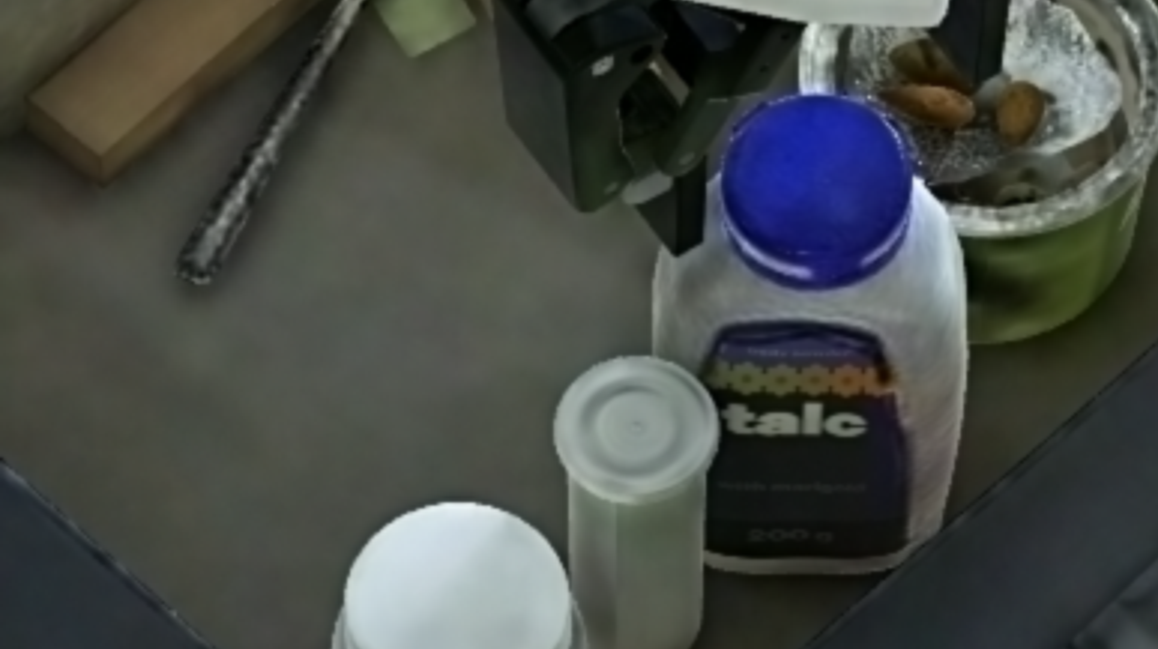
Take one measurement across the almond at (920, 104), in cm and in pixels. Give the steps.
Actual size: about 2.1 cm
Endpoints: (879, 100), (972, 109)
Size in the image = sqrt((972 - 879)^2 + (109 - 100)^2) = 93 px
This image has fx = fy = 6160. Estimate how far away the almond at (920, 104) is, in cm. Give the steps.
Depth = focal length * actual size / size in the image = 6160 * 2.1 / 93 = 139.1 cm
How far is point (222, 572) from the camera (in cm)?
138.2
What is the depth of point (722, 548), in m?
1.373
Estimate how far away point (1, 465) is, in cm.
126.6
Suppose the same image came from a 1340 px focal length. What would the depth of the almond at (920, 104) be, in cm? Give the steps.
Depth = focal length * actual size / size in the image = 1340 * 2.1 / 93 = 30.3 cm
